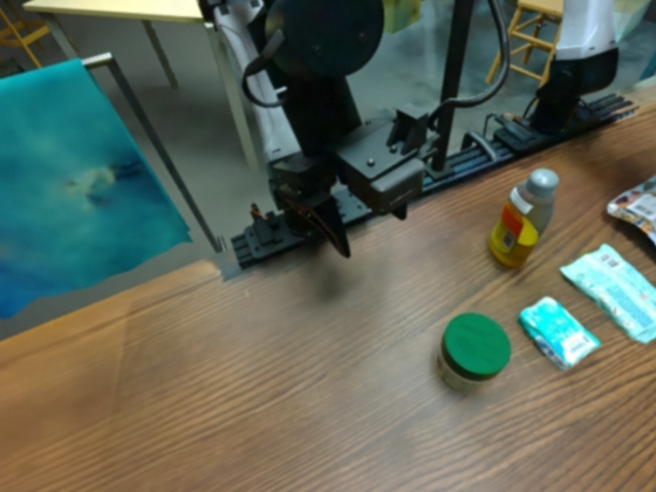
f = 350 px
I want to know how far the light green packet located at (647, 311) is from the bottle located at (525, 220). (Unit: centimeters) Number only.
Answer: 19.5
how far pixel (171, 327) from pixel (89, 315)
(Unit: centimeters) Number only.
Answer: 14.0
How far does the camera sit from the bottle located at (525, 220)? (Unit: centimeters) Number only.
Answer: 44.2
Relative to the camera, is pixel (224, 329) farther off than pixel (364, 458)?
Answer: Yes
